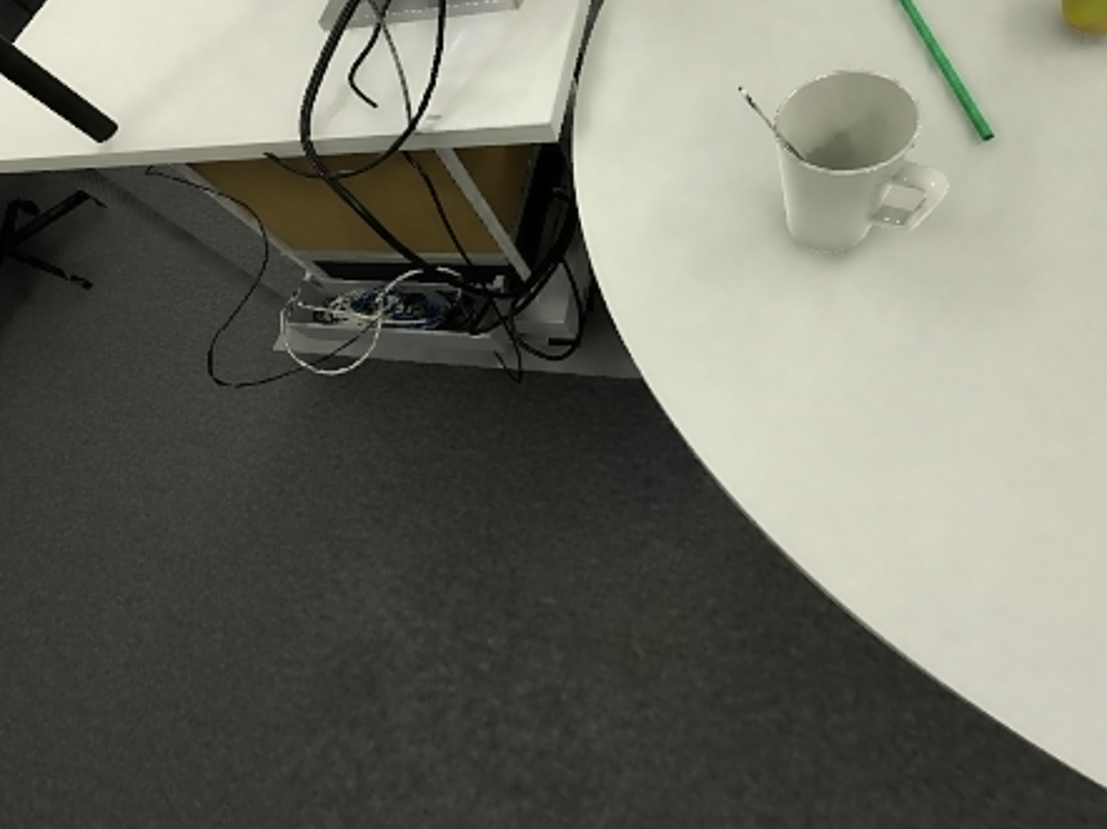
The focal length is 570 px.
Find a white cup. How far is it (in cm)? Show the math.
Location: (865, 128)
Endpoints: (829, 72), (874, 225)
Size in the image = sqrt((874 - 829)**2 + (225 - 72)**2) = 159 px
Real size ~ 11.0 cm
Depth = focal length * real size / size in the image = 570 * 11.0 / 159 = 39.4 cm
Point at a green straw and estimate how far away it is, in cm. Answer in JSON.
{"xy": [947, 71], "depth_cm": 48.6}
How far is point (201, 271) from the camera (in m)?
1.747
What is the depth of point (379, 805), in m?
1.018
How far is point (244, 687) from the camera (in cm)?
116.8
